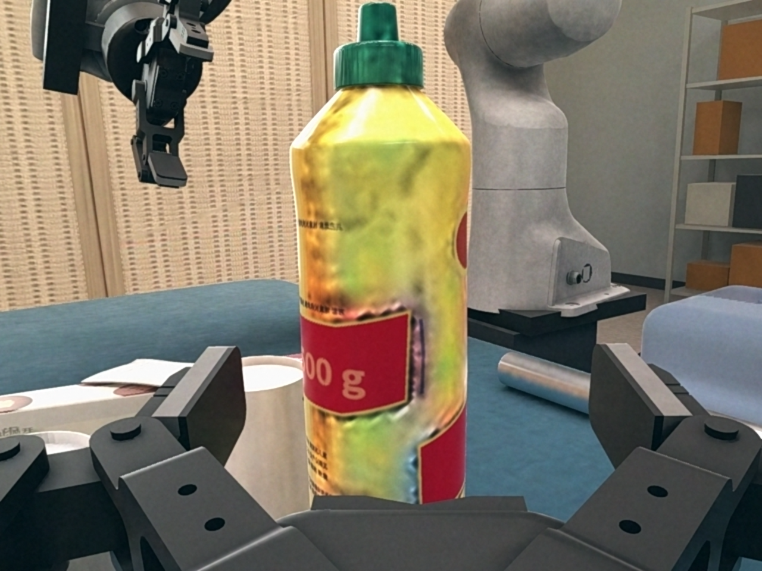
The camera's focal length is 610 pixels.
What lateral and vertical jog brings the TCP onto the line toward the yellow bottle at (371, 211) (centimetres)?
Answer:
Correction is 1.3 centimeters left and 3.4 centimeters up.
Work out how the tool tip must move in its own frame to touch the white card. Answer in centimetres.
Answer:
Approximately 18.4 centimeters left, 11.5 centimeters down and 23.8 centimeters forward.
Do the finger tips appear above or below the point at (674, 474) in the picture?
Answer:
In the picture, the finger tips are above the point at (674, 474).
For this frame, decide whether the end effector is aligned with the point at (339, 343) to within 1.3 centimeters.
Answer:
nope
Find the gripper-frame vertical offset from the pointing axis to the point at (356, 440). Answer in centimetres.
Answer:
Approximately 4.0 centimeters down.
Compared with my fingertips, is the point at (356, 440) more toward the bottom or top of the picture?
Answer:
The point at (356, 440) is nearer the bottom of the picture than the fingertips.
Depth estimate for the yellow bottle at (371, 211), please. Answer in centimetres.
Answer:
I'd estimate 18.2 centimeters.
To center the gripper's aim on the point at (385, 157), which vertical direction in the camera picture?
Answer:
Shift up, then it points at the point at (385, 157).
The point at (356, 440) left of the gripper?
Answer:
yep
